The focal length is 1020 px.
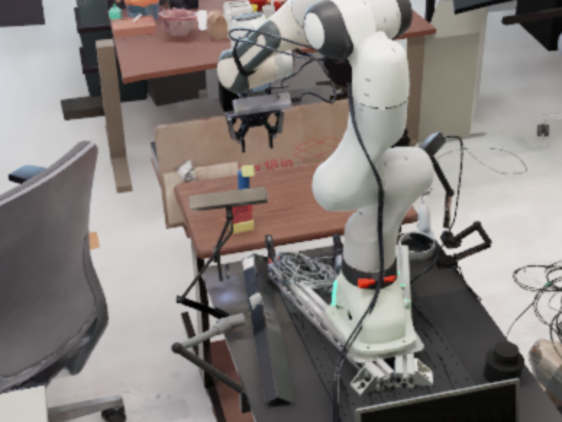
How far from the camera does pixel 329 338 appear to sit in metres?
2.243

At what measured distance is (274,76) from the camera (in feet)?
7.475

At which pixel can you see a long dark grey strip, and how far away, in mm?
(257,286), 2404 mm

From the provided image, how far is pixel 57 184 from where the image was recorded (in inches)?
91.11

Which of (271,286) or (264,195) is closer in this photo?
(264,195)

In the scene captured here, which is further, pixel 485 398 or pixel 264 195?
pixel 264 195

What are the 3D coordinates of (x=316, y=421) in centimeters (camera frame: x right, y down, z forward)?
(7.2, 42.4, 206.1)

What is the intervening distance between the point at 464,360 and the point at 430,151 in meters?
0.509

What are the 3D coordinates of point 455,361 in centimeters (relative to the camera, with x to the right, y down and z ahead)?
(37.4, 32.3, 219.2)

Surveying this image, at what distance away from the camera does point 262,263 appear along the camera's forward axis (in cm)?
249.9

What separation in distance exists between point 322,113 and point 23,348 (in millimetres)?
1067

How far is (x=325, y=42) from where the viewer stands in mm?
1889

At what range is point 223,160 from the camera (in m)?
2.896

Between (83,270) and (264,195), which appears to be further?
(83,270)

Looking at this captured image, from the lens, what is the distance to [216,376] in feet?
6.954

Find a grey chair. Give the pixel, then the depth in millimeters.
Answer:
[21, 318], 2453 millimeters

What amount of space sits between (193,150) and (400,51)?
1083 mm

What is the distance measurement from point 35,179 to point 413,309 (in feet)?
2.967

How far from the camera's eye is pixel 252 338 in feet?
7.462
